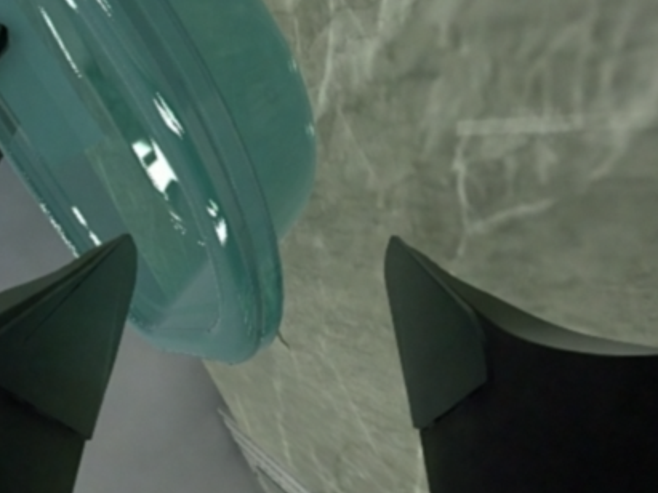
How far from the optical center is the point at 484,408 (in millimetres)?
91

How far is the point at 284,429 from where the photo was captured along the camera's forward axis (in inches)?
17.38

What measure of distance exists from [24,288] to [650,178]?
143mm

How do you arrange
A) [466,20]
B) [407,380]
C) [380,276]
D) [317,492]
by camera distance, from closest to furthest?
[466,20]
[407,380]
[380,276]
[317,492]

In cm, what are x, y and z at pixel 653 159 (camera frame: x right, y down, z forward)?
(7.1, -2.0, 10.6)

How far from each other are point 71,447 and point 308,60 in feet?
0.46

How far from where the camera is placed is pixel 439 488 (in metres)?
0.12

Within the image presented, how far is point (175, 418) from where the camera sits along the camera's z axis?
59.0cm

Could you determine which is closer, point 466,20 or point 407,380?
point 466,20

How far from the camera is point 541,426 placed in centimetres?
7.2

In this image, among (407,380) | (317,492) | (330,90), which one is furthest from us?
(317,492)

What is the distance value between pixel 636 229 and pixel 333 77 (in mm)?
98

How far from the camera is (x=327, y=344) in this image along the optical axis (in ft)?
0.89

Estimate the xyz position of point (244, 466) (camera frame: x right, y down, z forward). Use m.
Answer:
(-0.134, 0.333, 0.682)

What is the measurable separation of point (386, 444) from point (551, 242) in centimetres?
20.2

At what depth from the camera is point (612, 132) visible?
108 mm

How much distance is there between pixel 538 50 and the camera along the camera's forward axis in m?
0.11

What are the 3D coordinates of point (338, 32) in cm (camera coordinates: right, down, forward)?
(0.2, -6.9, 14.1)

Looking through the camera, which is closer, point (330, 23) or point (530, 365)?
point (530, 365)

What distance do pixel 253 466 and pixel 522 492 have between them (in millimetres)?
687

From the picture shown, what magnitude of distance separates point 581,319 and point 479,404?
0.07 m

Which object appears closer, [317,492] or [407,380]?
[407,380]

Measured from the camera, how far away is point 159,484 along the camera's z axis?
58.6 cm
